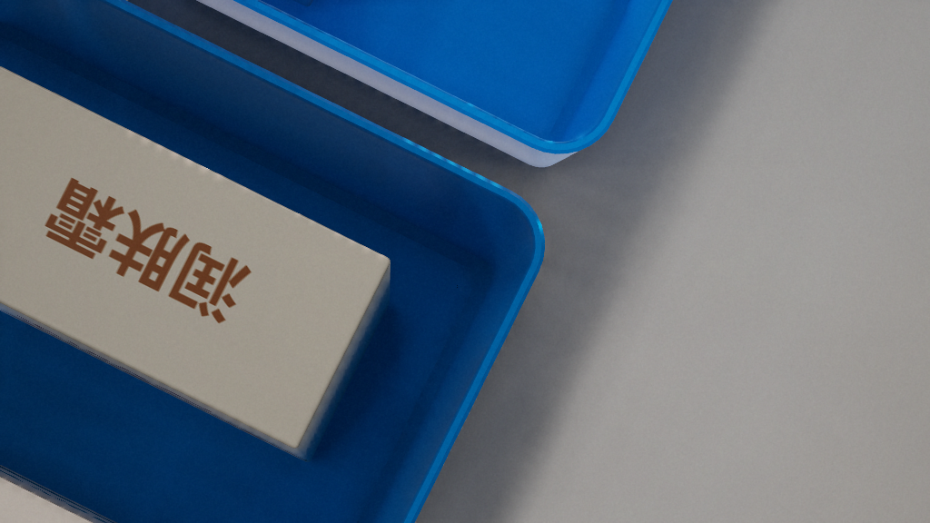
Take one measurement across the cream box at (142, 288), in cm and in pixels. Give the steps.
Physical size ≈ 4.1 cm
Opposite edges: (106, 363), (203, 167)
Size in pixels = √((203 - 106)² + (363 - 167)²) = 219 px
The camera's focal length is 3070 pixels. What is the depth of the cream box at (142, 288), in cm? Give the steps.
Depth = focal length × physical size / size in pixels = 3070 × 4.1 / 219 = 57.5 cm
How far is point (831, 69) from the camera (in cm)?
68.4
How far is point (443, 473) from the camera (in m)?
0.674
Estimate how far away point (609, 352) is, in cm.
67.7
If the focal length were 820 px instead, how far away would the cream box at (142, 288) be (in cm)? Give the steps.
Depth = focal length × physical size / size in pixels = 820 × 4.1 / 219 = 15.4 cm
